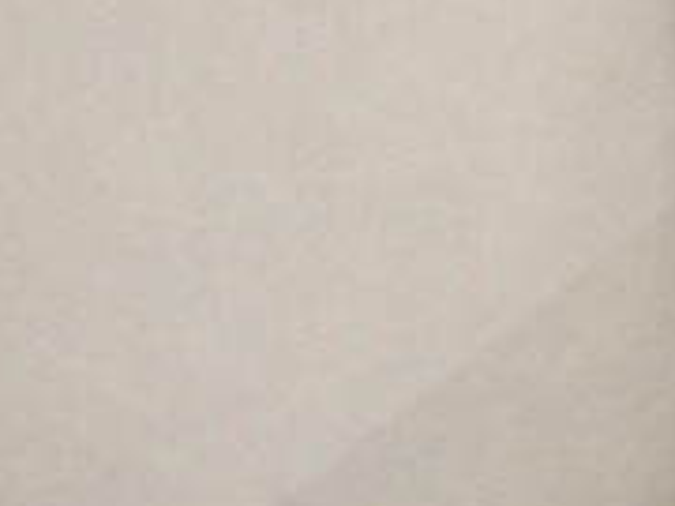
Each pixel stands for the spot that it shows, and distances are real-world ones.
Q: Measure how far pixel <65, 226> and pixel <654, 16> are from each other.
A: 54.7 centimeters
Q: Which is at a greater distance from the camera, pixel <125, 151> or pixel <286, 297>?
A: pixel <286, 297>
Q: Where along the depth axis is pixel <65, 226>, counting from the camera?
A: 70.1 centimeters
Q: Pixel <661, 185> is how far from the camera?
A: 106.3 centimeters
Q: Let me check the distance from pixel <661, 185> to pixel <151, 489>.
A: 58.1 centimeters
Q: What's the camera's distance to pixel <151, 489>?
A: 85.1 centimeters
